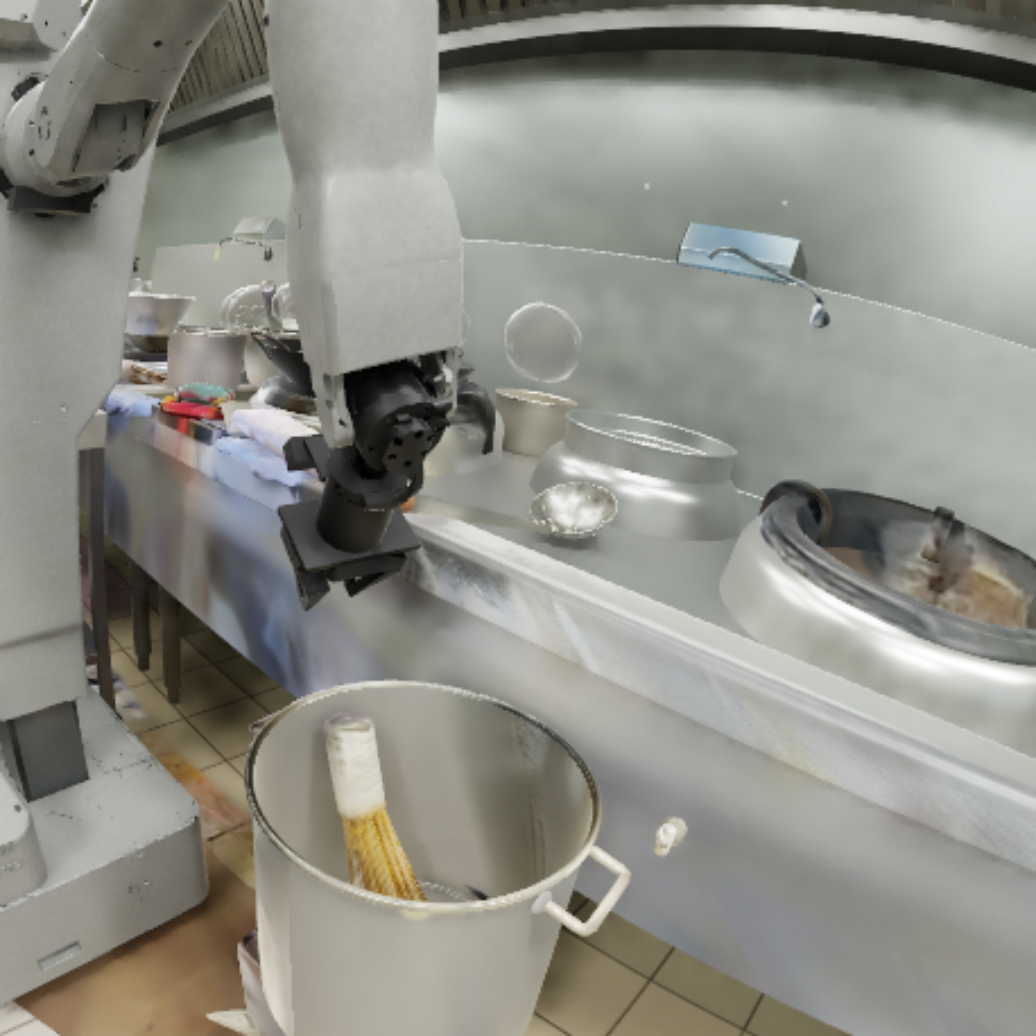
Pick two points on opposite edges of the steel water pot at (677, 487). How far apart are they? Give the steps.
Real span: about 35.4 cm
Opposite edges: (547, 451), (739, 499)
Apparent span = sqrt((739 - 547)^2 + (499 - 451)^2) = 198 px
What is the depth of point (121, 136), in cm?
47.7
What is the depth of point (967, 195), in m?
1.08
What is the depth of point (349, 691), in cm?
64.3
